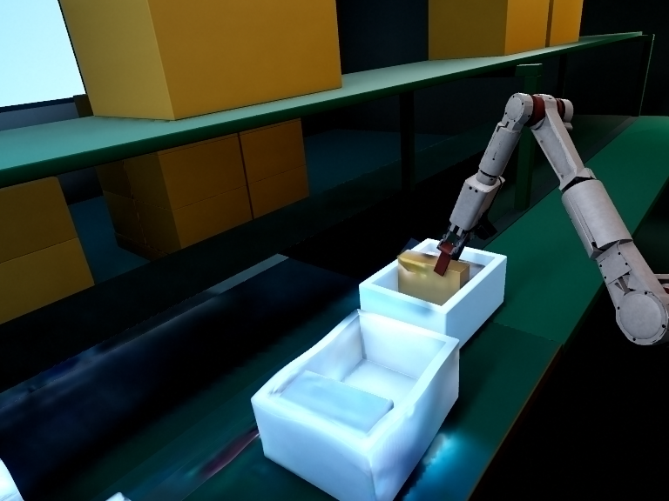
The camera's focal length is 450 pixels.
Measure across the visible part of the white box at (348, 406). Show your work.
Physical size ≈ 27.6 cm
Opposite edges: (305, 479), (399, 321)
Size in pixels = sqrt((399 - 305)^2 + (479 - 321)^2) = 184 px
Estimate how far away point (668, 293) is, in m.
0.525
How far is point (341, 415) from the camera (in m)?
0.585
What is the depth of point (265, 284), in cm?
115.9
